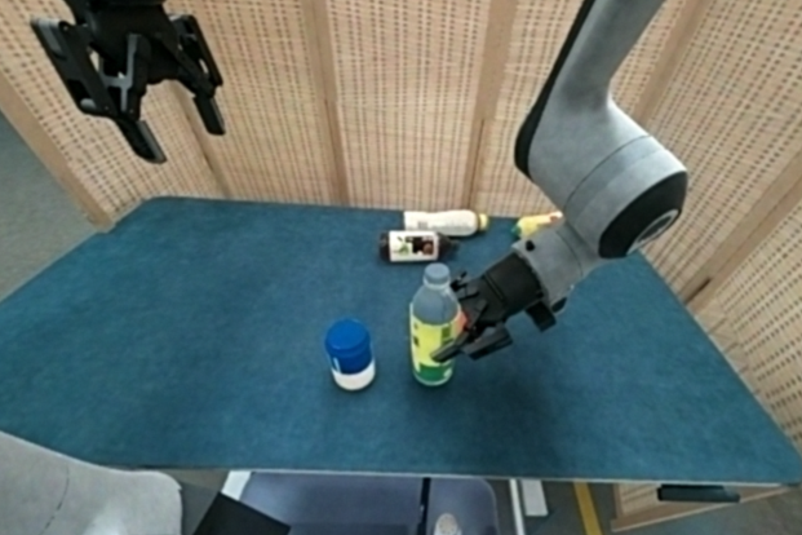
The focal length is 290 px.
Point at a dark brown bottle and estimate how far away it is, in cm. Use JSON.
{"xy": [425, 247], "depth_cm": 68.4}
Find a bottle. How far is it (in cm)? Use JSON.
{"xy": [429, 335], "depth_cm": 36.9}
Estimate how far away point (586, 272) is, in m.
0.361
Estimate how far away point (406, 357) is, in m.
0.529
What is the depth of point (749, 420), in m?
0.486
